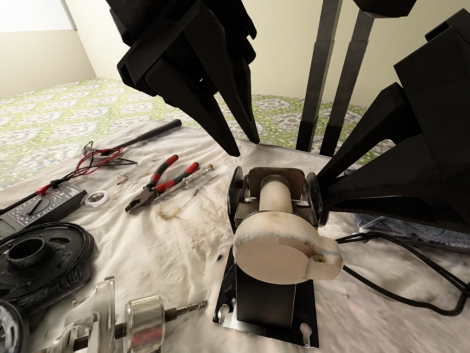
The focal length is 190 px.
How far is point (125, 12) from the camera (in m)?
0.120
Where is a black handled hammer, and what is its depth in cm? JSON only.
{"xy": [154, 132], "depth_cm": 55.0}
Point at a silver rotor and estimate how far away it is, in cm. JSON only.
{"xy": [148, 332], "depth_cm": 16.7}
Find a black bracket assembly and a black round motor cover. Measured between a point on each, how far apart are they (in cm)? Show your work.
Black bracket assembly: pixel (282, 287), depth ≈ 16.0 cm
Black round motor cover: pixel (59, 268), depth ≈ 24.8 cm
Difference across the image ≈ 26.4 cm
Depth difference = 24.8 - 16.0 = 8.8 cm
Distance = √(difference across the image² + depth difference²) = √(26.4² + 8.8²) = 27.8 cm
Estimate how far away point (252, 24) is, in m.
0.154
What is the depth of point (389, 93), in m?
0.095
